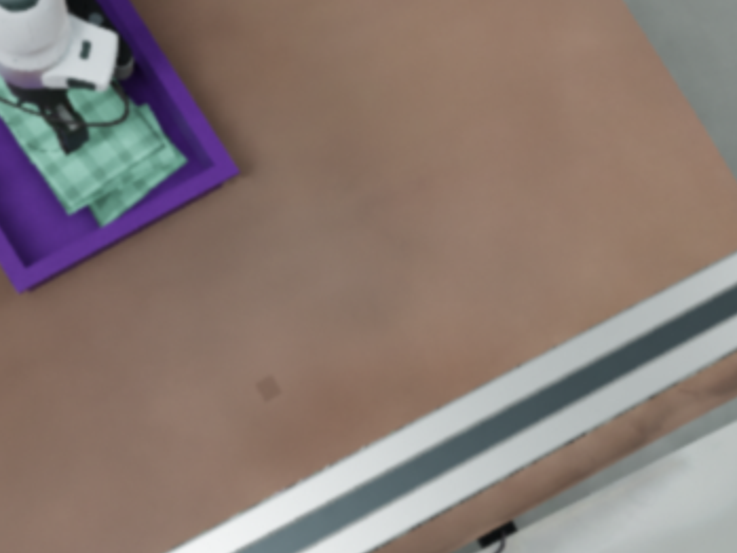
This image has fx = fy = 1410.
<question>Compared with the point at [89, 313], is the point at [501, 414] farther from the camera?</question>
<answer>No.</answer>
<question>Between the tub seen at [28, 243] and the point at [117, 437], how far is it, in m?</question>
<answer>It comes to 0.27m.</answer>
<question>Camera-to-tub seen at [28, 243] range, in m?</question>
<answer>1.77m, roughly.</answer>
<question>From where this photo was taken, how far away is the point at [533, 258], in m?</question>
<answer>Close to 1.85m.</answer>
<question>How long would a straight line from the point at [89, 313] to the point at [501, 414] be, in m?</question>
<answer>About 1.22m.</answer>
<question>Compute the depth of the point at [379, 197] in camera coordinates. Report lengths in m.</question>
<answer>Depth: 1.85m.</answer>
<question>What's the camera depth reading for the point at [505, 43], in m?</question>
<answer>Somewhere near 1.93m.</answer>
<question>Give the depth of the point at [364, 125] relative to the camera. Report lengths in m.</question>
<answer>Close to 1.87m.</answer>
